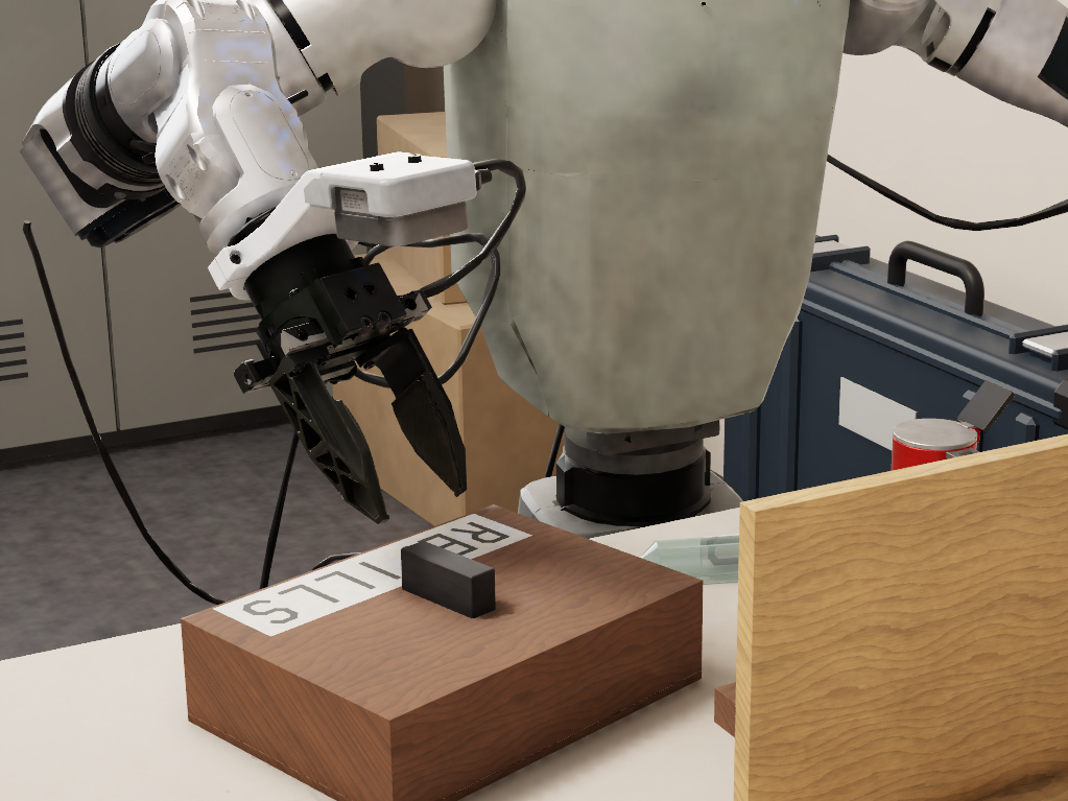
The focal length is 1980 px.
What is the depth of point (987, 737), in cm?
75.5
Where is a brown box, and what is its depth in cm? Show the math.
Location: (577, 640)
Edge pixels: (237, 738), (687, 574)
Apparent span = sqrt((687 - 237)^2 + (738 - 574)^2) = 479 px
True span ≈ 20.4 cm
Depth = focal length * true span / apparent span = 1980 * 20.4 / 479 = 84.3 cm
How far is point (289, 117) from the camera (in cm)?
87.3
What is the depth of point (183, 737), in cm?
83.2
